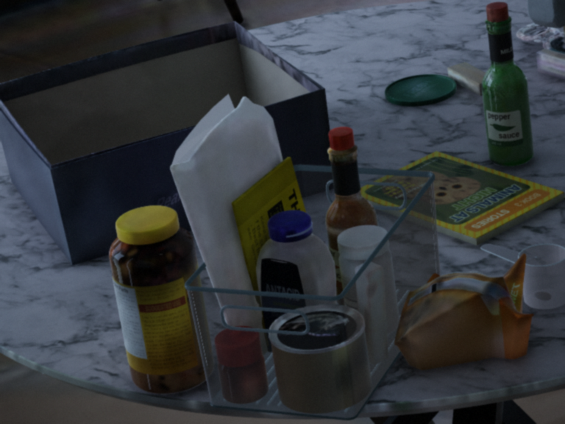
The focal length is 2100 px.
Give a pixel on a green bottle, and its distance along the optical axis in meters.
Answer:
(514,138), 2.248 meters

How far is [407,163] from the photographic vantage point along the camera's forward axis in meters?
2.309

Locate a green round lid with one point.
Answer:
(410, 96)

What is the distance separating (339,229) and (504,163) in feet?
1.161

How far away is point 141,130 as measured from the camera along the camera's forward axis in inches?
96.35

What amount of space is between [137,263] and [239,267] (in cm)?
10.2

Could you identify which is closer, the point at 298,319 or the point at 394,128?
the point at 298,319

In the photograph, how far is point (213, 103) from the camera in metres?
2.469

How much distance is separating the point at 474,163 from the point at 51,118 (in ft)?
1.616

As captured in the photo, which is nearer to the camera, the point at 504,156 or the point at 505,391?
the point at 505,391

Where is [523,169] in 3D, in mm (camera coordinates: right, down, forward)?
(258, -45, 2255)

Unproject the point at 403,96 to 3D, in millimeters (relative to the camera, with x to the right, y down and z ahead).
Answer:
(142, -135, 2474)

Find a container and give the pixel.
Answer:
(317, 363)

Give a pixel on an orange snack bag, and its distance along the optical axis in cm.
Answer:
[482,309], 186.9 cm

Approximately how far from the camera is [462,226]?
2.128 metres

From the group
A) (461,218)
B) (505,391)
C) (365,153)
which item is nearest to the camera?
(505,391)

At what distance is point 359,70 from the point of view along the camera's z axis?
2584 mm

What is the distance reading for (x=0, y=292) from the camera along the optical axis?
215.1 cm

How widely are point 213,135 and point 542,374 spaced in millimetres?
360

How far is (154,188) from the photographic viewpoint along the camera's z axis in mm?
2189

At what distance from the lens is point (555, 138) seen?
7.611 ft

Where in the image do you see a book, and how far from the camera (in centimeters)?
(458, 184), 222.0 centimeters
